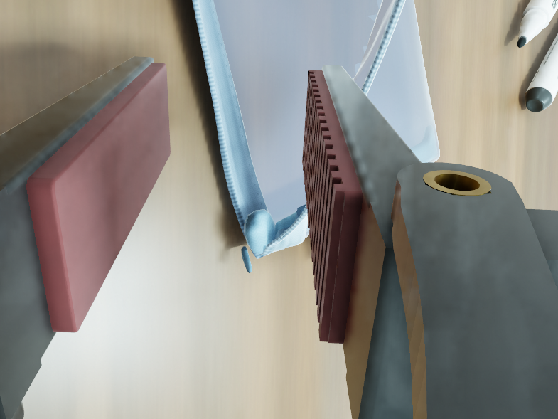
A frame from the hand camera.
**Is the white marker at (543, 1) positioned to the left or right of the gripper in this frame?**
right

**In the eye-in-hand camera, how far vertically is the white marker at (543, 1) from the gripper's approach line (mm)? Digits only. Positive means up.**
5

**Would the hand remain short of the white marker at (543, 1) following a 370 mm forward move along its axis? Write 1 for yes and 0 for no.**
0

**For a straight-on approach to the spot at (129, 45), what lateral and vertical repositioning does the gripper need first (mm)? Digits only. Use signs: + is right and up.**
-33, 9

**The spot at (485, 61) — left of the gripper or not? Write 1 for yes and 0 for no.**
0

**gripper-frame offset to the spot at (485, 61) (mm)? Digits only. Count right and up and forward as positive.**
123, -23, 195

